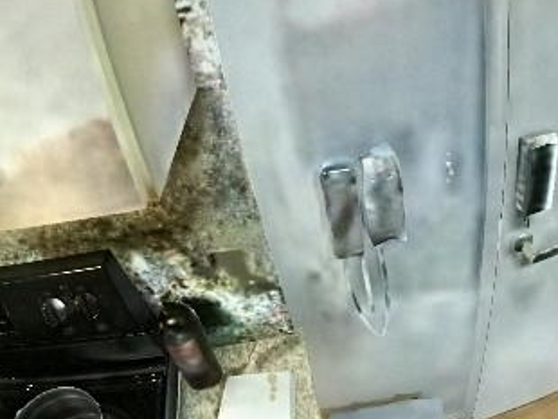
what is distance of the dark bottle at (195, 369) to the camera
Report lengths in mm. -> 860 millimetres
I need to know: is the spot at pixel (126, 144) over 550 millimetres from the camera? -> Nope
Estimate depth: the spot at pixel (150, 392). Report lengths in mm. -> 859 millimetres
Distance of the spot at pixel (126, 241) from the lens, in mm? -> 813 millimetres
